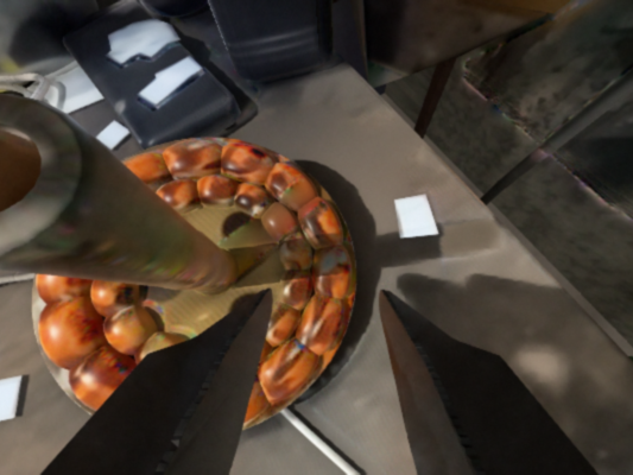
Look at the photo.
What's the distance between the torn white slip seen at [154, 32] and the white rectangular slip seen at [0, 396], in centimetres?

23.8

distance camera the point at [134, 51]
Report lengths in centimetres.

19.0

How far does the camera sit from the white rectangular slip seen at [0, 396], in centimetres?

13.5

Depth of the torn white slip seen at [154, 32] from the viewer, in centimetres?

19.7

